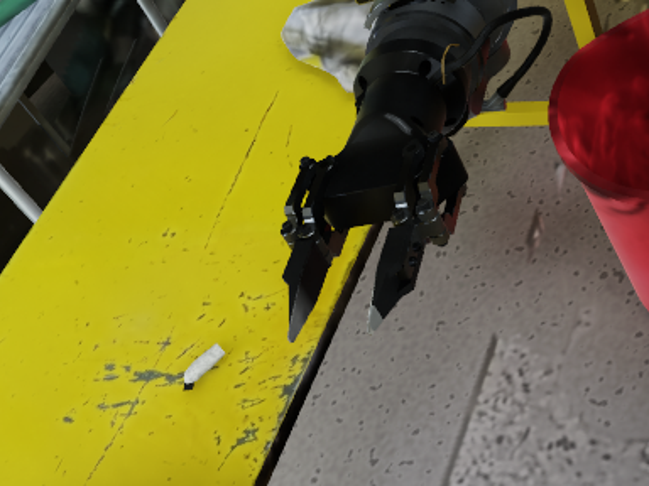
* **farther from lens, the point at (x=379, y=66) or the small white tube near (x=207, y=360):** The small white tube near (x=207, y=360).
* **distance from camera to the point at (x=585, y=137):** 121.5 centimetres.
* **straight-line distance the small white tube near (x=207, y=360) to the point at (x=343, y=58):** 30.7 centimetres.
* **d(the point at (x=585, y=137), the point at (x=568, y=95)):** 6.5 centimetres.
